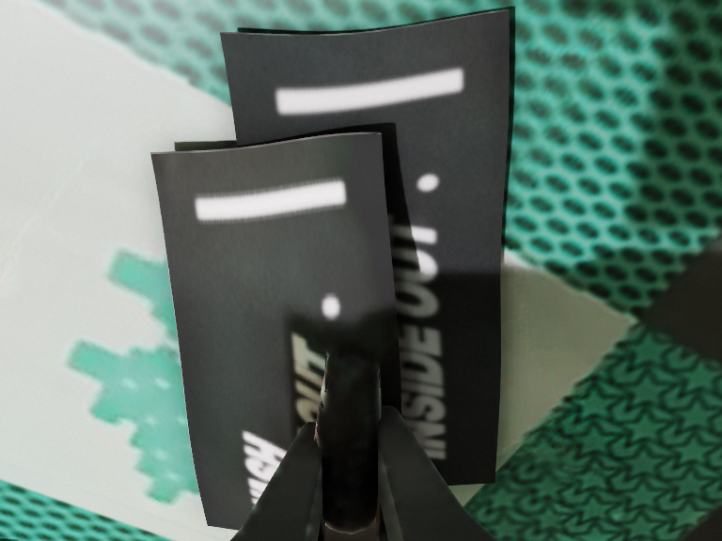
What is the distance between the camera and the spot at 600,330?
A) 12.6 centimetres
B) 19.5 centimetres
A
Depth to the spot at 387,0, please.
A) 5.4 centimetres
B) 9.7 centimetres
B
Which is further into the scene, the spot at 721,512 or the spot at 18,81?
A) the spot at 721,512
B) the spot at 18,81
A
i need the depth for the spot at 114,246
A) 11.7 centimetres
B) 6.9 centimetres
A
